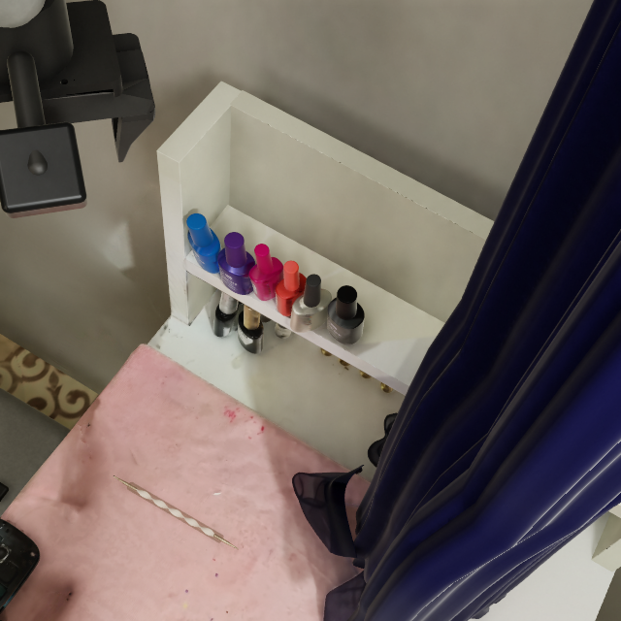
1. hey which is further back, the dark grey polish bottle located at [352, 328] or the nail polish bottle located at [219, 322]
The nail polish bottle.
2. Is it more than 1 m from the camera to the purple gel polish bottle located at [237, 276]?
Nope.
3. Report the point-to-point distance between the nail polish bottle located at [219, 322] and the silver bottle located at [307, 316]. Report lengths in m.
0.154 m.
4. Which one is closer to the lens, the point at [160, 317] or the silver bottle located at [307, 316], in this image?
The silver bottle located at [307, 316].
5. Which is closer to the camera if you compare the point at [497, 13] and the point at [358, 453]?
The point at [497, 13].
6. Estimate how far from the lens the point at [372, 126] is. Report lengths in m.
0.718 m.
7. Could you estimate how far the point at [176, 490] is from the camera? Report lengths in m.
0.793 m.
8. If you measured from the camera, would the point at [142, 268] or the point at [515, 321] be closer?
The point at [515, 321].
